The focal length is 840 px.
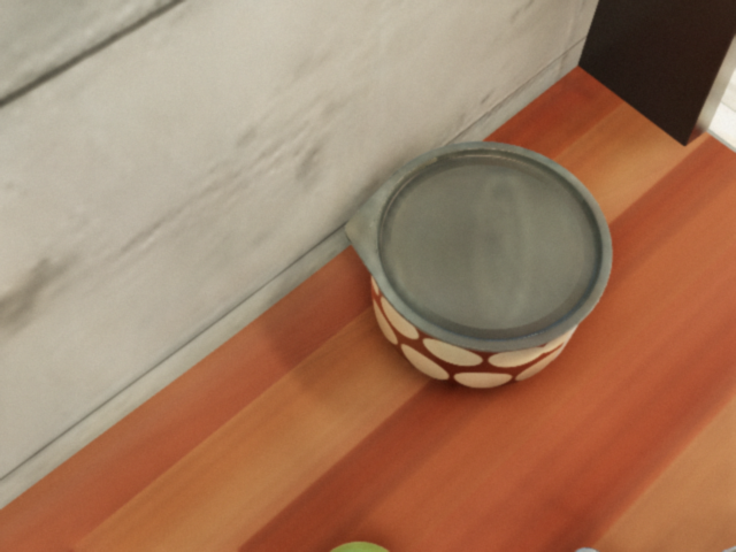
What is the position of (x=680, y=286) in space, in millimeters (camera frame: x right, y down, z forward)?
(92, 3, 249)

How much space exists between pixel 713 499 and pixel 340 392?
4.01 inches

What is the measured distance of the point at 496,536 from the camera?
0.704ft

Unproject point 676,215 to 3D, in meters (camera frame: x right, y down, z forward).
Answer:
(0.096, -0.019, 0.261)

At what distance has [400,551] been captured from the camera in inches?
8.37

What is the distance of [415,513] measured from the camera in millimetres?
217

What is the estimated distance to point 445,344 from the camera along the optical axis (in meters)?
0.210

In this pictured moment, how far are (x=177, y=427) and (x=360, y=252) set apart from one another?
0.069 metres

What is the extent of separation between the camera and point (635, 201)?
0.865ft

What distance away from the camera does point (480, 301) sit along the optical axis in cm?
21.4

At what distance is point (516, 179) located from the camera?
0.762 feet

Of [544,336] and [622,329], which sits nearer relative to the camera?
[544,336]

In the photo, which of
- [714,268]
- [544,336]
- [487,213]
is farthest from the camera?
[714,268]

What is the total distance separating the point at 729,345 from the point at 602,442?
4.9 centimetres

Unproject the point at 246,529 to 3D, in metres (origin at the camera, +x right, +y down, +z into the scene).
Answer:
(-0.031, 0.065, 0.215)

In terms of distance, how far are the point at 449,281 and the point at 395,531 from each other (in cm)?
6.6

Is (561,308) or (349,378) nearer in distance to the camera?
(561,308)

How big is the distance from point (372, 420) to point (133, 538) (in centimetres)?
6.8

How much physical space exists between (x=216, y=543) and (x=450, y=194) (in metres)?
0.110

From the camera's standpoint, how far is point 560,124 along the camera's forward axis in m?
0.278

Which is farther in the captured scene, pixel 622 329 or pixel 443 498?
pixel 622 329

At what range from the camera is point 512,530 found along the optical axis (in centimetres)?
21.5

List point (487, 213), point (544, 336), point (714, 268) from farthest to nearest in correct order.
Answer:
point (714, 268)
point (487, 213)
point (544, 336)
